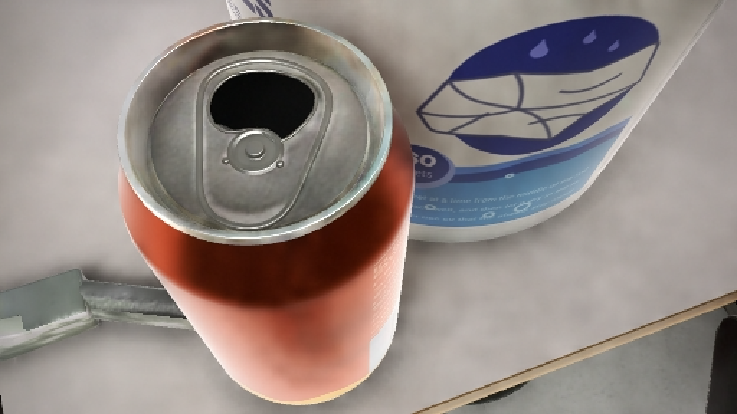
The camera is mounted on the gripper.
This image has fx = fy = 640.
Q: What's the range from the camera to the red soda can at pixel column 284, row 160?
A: ~12.8 cm
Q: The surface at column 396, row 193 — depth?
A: ~13.3 cm
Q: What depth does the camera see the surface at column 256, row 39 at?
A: ~14.3 cm
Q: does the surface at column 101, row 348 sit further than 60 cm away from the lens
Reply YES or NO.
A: NO
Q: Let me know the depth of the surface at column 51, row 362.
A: ~22.5 cm
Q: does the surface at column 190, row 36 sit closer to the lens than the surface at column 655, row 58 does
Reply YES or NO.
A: YES
